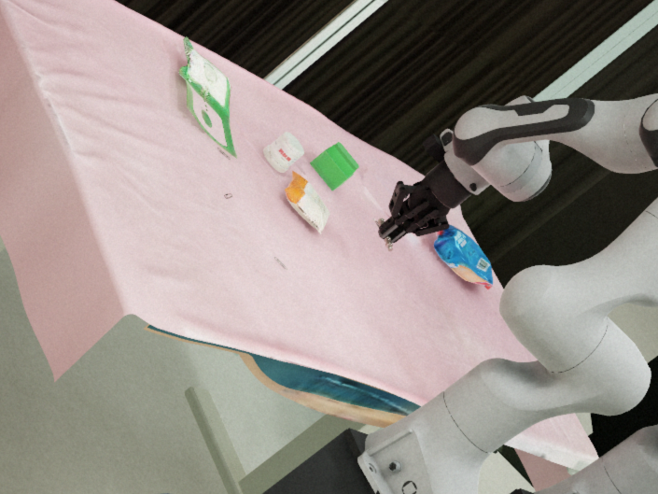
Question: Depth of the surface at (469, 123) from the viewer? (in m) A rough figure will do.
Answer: 2.6

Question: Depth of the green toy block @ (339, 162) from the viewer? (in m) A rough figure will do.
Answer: 3.0

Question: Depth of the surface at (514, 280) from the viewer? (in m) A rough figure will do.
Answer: 2.2

